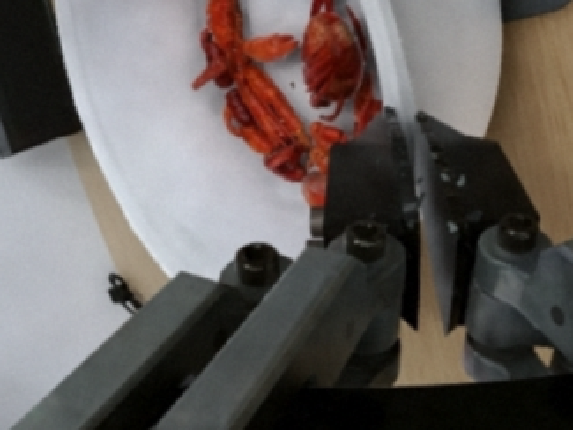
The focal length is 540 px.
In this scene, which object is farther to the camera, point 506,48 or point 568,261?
point 506,48

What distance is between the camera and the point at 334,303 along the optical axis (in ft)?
0.16

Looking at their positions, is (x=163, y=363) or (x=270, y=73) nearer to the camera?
(x=163, y=363)

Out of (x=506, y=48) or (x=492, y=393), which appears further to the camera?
(x=506, y=48)

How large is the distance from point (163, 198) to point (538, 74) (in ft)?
0.65

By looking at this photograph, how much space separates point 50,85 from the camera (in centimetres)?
54.3

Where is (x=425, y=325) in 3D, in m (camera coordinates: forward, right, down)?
(0.287, 0.076, 0.063)

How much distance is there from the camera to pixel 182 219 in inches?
11.06

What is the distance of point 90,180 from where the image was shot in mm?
650

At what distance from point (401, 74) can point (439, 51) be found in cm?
3.0

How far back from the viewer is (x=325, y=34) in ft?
0.68

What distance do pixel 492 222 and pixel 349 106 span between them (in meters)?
0.18

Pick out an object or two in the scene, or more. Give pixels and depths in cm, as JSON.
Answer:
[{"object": "red shell scraps", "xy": [327, 34], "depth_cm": 20.6}]

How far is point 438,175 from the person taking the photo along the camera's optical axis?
0.266 feet

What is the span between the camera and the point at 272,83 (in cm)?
28.1

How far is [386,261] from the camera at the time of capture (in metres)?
0.06

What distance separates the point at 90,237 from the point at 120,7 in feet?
1.62

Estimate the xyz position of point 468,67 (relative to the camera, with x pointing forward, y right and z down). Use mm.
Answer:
(147, 54, -42)
